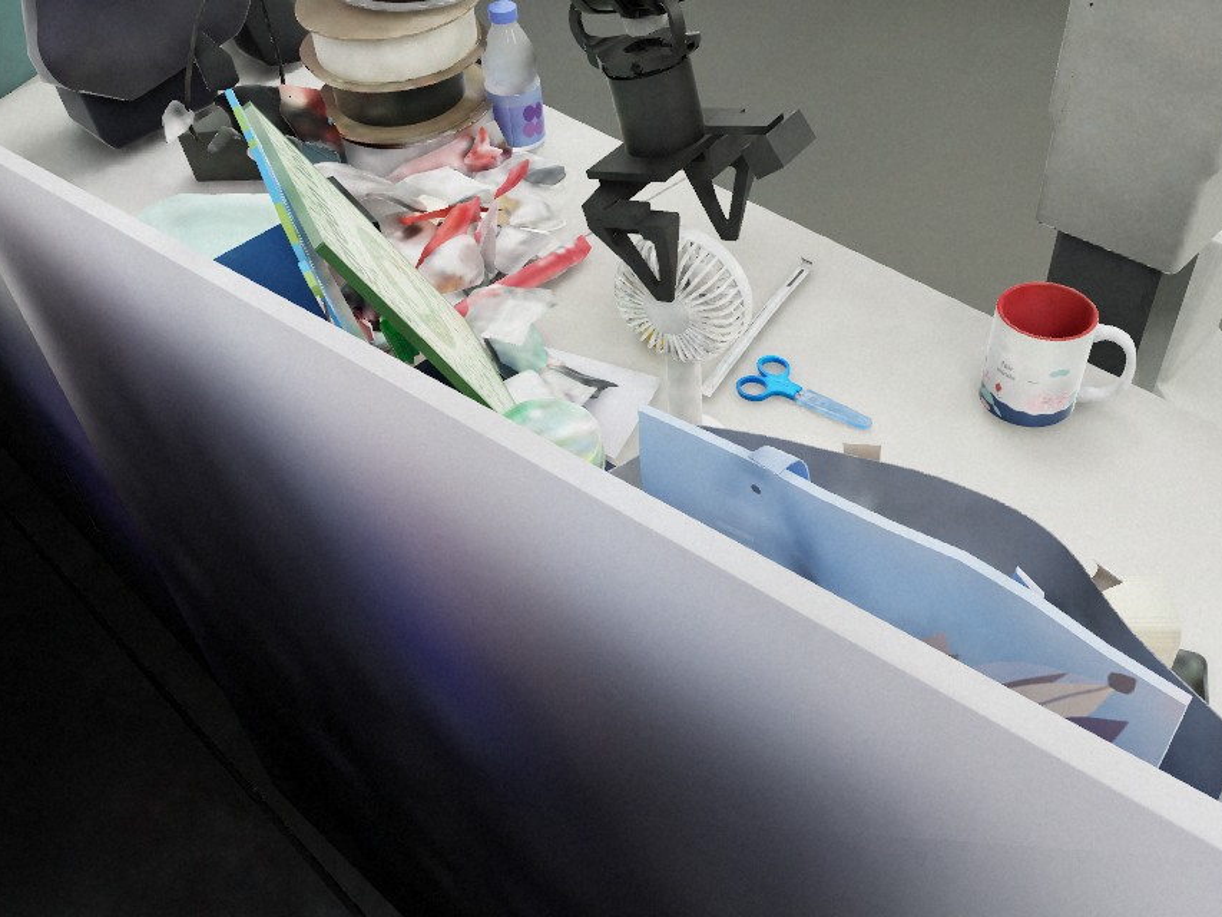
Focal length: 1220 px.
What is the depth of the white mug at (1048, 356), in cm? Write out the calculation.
Physical size ≈ 12.0 cm
Opposite edges: (988, 344), (1133, 374)
Apparent size = √((1133 − 988)² + (374 − 344)²) = 148 px
Depth = focal length × physical size ÷ apparent size = 1220 × 12.0 ÷ 148 = 98.9 cm
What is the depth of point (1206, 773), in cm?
56.2
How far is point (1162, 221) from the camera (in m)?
1.23
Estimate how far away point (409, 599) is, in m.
0.85
